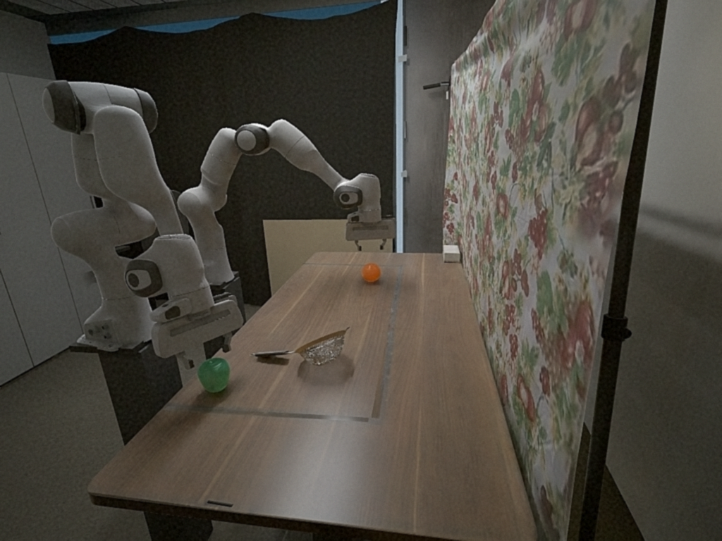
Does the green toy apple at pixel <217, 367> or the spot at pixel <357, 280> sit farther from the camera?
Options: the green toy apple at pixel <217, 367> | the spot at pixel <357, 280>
the spot at pixel <357, 280>
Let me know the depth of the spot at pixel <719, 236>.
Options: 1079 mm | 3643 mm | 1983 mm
1079 mm
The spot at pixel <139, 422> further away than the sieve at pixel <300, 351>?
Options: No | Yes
Yes
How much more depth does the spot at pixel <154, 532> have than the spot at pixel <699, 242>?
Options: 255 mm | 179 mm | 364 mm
179 mm
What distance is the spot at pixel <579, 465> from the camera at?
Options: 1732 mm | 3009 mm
1732 mm
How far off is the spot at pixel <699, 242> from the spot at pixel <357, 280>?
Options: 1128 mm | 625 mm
1128 mm
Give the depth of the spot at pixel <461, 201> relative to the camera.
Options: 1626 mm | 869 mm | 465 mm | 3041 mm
1626 mm
